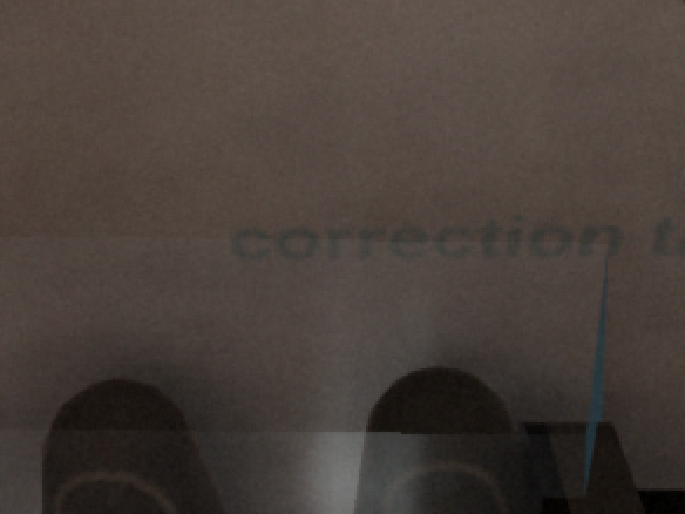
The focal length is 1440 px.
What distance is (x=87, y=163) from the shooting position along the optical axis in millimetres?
96

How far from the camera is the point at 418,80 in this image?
91 mm

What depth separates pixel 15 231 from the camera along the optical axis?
10.0 cm

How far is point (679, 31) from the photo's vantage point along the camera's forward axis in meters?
0.088

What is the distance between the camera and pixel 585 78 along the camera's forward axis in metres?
0.091

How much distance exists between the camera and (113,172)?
0.317ft

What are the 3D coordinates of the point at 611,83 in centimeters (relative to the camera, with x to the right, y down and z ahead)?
(1.7, -1.1, 9.1)

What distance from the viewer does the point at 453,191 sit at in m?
0.098

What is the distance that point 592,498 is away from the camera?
0.323 feet

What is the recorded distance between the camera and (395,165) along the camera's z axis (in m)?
0.096

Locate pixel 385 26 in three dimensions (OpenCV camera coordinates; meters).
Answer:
(0.003, -0.014, 0.088)
